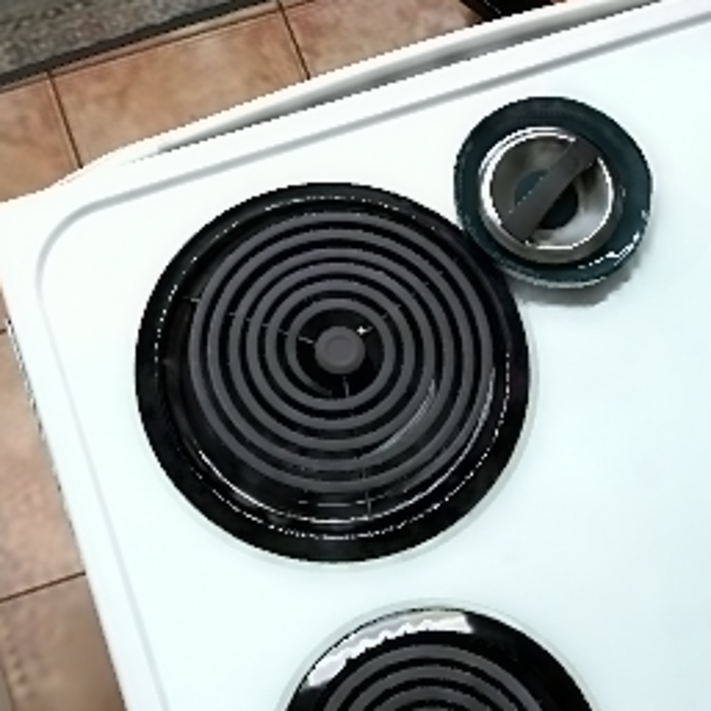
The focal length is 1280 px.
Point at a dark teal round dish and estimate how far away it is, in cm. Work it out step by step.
Pixel: (532, 114)
Edge pixels: (453, 192), (652, 192)
Size in the image = 652 − 453 = 199 px
Real size ≈ 12.8 cm
Distance from the camera = focal length × real size / size in the image = 1280 × 12.8 / 199 = 82.3 cm
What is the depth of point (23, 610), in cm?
163.6
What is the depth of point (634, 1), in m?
0.964
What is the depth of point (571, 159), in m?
0.814
